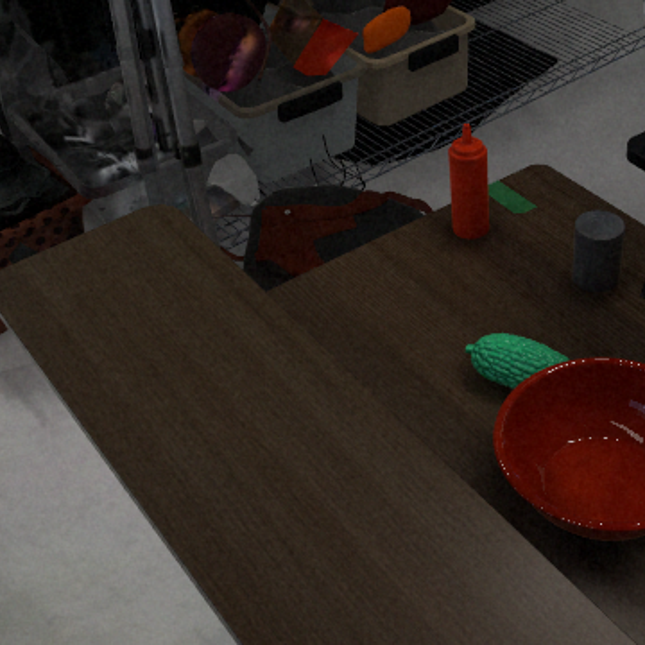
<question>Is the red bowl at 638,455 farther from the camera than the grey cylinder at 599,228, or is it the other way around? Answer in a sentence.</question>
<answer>When the red bowl at 638,455 and the grey cylinder at 599,228 are compared by camera distance, the farther is the grey cylinder.</answer>
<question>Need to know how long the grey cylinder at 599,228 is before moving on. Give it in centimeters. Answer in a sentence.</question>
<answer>From one end to the other, the grey cylinder at 599,228 is roughly 7.1 cm.</answer>
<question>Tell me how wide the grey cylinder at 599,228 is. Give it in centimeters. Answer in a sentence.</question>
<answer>The real width of the grey cylinder at 599,228 is roughly 4.3 cm.</answer>
